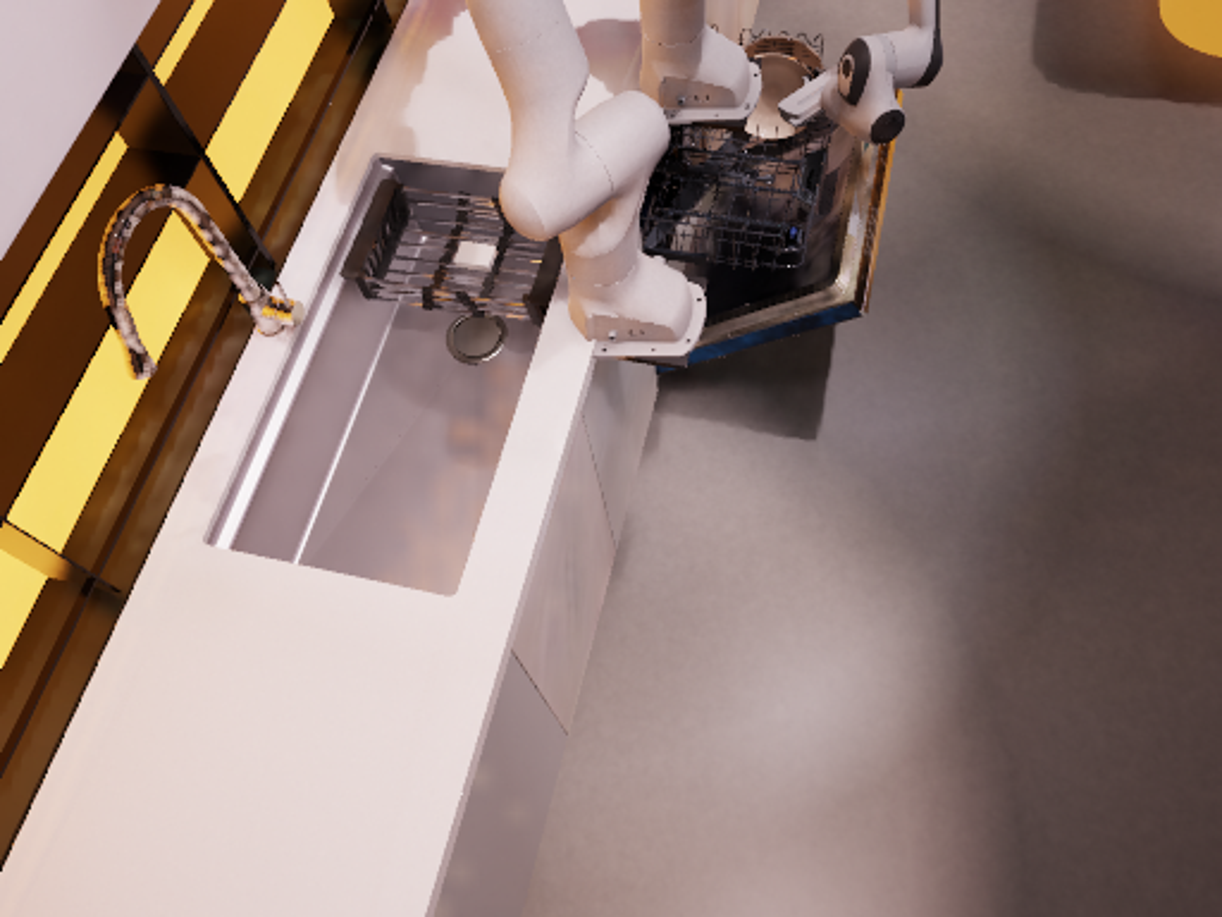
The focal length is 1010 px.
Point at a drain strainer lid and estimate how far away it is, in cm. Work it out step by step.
Pixel: (476, 333)
Edge pixels: (453, 337), (500, 337)
Apparent size = 500 - 453 = 47 px
True size ~ 9.0 cm
Depth = focal length * true size / apparent size = 1010 * 9.0 / 47 = 193.4 cm
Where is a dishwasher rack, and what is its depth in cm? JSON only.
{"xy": [686, 206], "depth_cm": 211.9}
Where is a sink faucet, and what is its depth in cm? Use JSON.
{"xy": [273, 323], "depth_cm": 164.1}
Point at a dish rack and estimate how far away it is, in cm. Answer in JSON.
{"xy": [371, 285], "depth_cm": 178.0}
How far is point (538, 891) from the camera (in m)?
2.04
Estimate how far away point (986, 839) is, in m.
2.00
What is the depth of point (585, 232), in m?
1.42
